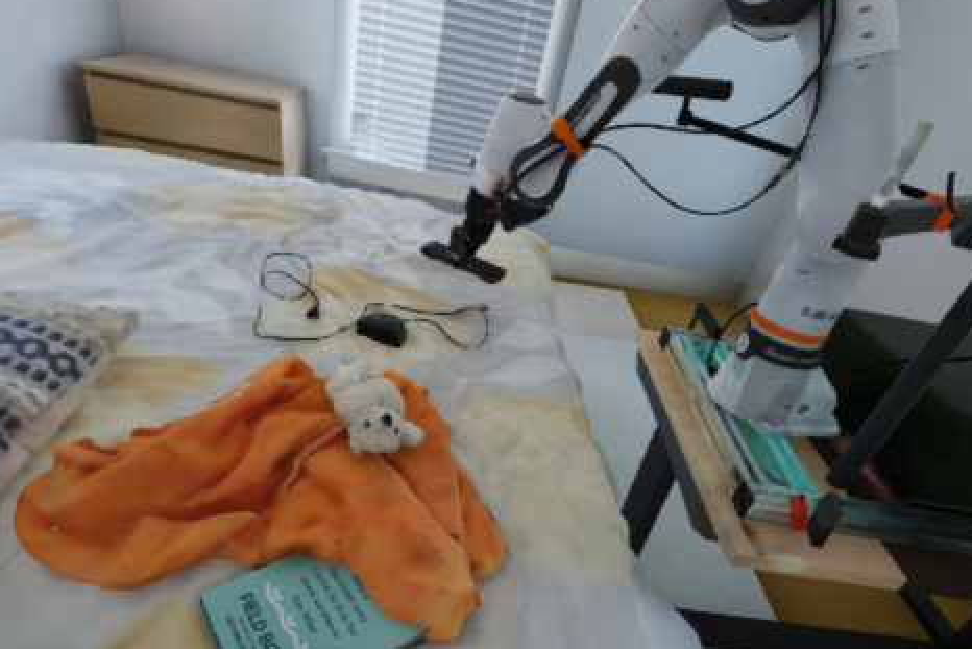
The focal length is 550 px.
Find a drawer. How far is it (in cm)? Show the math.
Pixel: (247, 122)
Opposite edges: (90, 101), (283, 136)
Span in the image = √((283 - 90)² + (136 - 101)²) = 196 px
True span ≈ 80.1 cm
Distance from the camera = focal length × true span / span in the image = 550 × 80.1 / 196 = 224.8 cm
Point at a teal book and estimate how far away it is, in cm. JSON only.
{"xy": [330, 629], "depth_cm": 56.4}
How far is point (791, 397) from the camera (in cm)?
89.0
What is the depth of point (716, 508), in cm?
79.6
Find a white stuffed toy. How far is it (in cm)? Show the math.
Pixel: (370, 401)
Opposite edges: (342, 422), (402, 394)
Span in the image = √((402 - 342)² + (422 - 394)²) = 66 px
True span ≈ 9.0 cm
Distance from the camera = focal length × true span / span in the image = 550 × 9.0 / 66 = 75.0 cm
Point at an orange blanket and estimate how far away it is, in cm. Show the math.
Pixel: (386, 512)
Opposite edges: (52, 449), (493, 518)
Span in the image = √((493 - 52)² + (518 - 449)²) = 446 px
True span ≈ 52.4 cm
Distance from the camera = focal length × true span / span in the image = 550 × 52.4 / 446 = 64.6 cm
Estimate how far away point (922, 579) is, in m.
0.754
